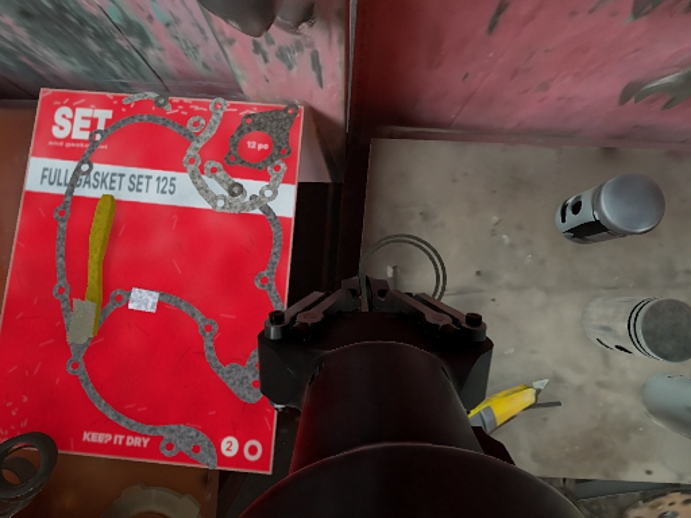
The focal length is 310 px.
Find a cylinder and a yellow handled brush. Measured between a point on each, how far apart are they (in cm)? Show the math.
Cylinder: pixel (652, 323), depth ≈ 26.9 cm
Yellow handled brush: pixel (89, 325), depth ≈ 24.1 cm
Offset in the image plane ≈ 46.7 cm
Depth offset = 26.9 - 24.1 = 2.8 cm
Straight-line distance = √(offset in the image plane² + depth offset²) = √(46.7² + 2.8²) = 46.8 cm
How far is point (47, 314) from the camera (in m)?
0.252
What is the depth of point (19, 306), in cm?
25.2
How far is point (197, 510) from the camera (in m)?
0.237
